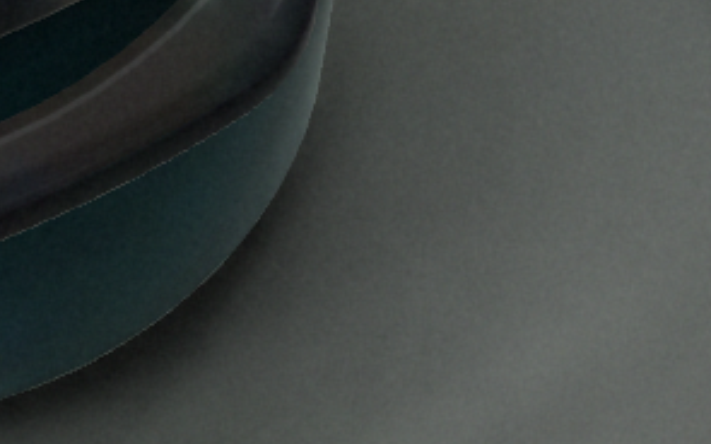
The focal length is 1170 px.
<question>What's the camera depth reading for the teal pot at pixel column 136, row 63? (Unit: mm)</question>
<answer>63 mm</answer>
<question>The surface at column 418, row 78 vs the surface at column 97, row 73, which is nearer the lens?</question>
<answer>The surface at column 97, row 73</answer>
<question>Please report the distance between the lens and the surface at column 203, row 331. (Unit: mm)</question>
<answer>139 mm</answer>
